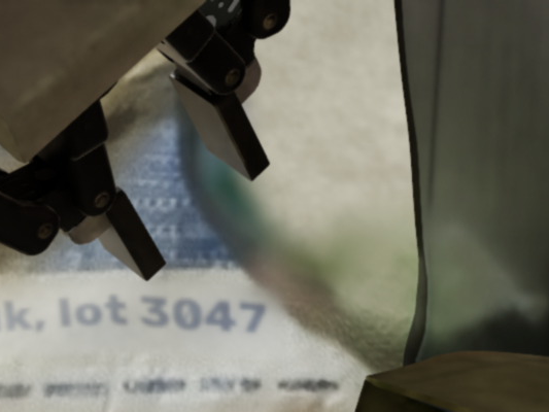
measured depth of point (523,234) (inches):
27.2
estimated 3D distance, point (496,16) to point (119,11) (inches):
15.7
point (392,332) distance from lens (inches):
26.3
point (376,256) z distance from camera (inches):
26.7
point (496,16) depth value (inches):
28.5
